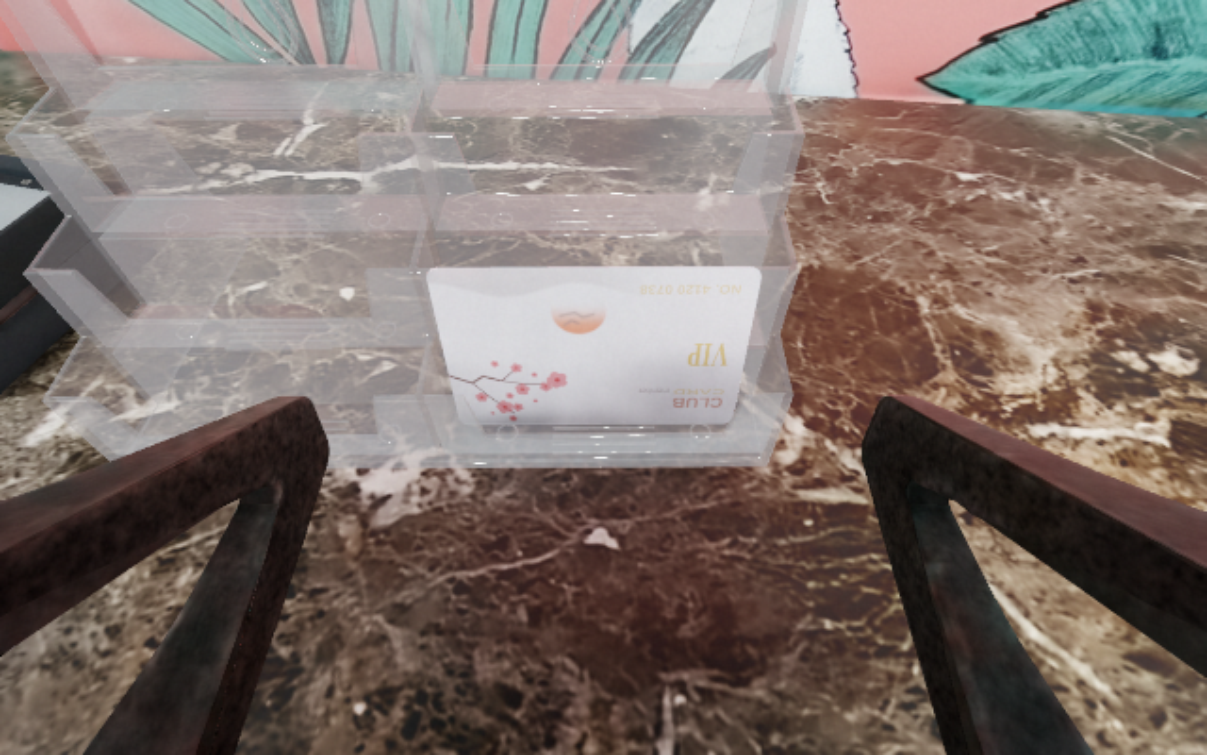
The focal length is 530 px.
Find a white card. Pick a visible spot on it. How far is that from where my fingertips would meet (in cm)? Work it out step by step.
Where the fingertips would meet: at (594, 430), depth: about 8.8 cm
White card: at (576, 333), depth: about 14.5 cm
Forward = object depth - fingertip depth = 14.5 - 8.8 = 5.7 cm
Right of the fingertips: about -0.6 cm
Down from the fingertips: about -2.1 cm
Straight-line distance = sqrt(forward^2 + right^2 + down^2) = sqrt(5.7^2 + (-0.6)^2 + (-2.1)^2) = 6.1 cm
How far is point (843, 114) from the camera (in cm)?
27.6
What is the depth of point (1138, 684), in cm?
12.9
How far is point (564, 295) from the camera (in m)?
0.14
